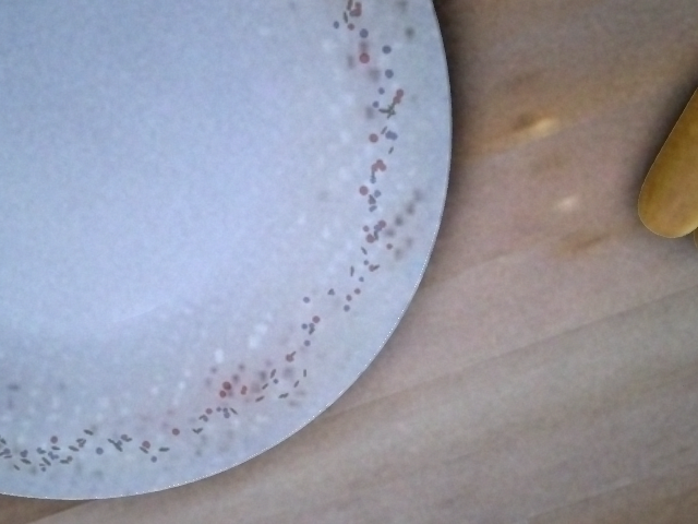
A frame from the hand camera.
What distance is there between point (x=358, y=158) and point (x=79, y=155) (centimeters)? Close to 9.4 centimeters.
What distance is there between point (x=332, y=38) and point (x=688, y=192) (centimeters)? Close to 12.3 centimeters.
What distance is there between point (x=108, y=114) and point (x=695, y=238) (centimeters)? Close to 20.2 centimeters.
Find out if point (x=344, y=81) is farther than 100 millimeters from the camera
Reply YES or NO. YES
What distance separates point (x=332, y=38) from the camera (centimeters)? It's roughly 24.1 centimeters from the lens.
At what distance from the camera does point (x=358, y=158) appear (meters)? About 0.251 meters.
